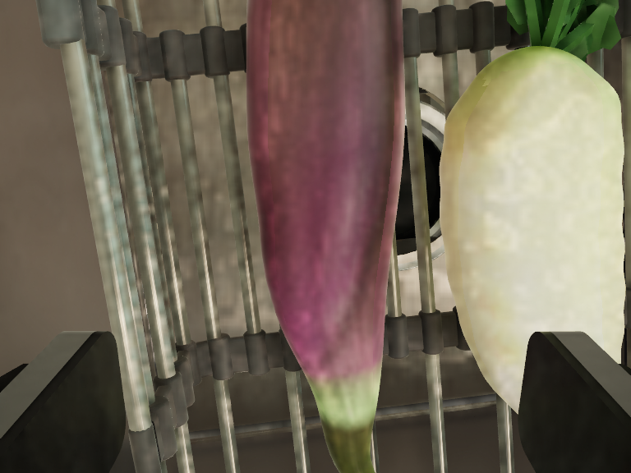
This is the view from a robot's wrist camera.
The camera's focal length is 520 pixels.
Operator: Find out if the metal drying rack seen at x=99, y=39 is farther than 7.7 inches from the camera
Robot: no
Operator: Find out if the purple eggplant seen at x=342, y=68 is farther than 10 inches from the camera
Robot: no
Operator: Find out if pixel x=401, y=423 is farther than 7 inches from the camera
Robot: yes
